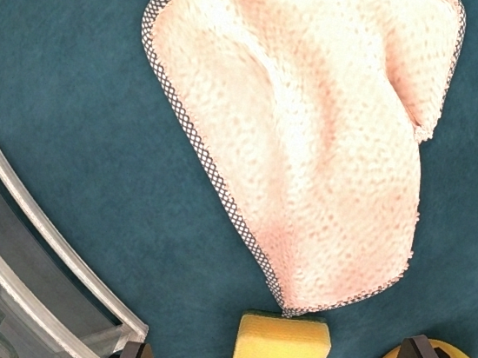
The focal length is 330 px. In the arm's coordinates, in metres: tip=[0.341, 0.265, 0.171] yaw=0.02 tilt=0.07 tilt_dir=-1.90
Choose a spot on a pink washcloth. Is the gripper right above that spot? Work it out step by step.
Pink washcloth: at (253, 75)
Going straight down, the gripper lands at: (273, 214)
Gap right in the picture ≈ -0.011 m
Gap up in the picture ≈ 0.084 m
Picture right, in the arm's axes = (cos(yaw), sin(yaw)) = (cos(0.02), sin(0.02)) = (1.000, 0.020)
Picture up, in the arm's axes = (-sin(yaw), cos(yaw)) = (-0.020, 1.000)
Move = gap right × picture right + gap up × picture up = -0.011 × (1.000, 0.020) + 0.084 × (-0.020, 1.000) = (-0.013, 0.084) m
Target = tip + move = (0.341, 0.265) + (-0.013, 0.084) = (0.328, 0.349) m
Distance to move = √((-0.013)² + 0.084²) = 0.085 m
Lined up (within 0.02 m)? 0.085 ≥ 0.02, so no
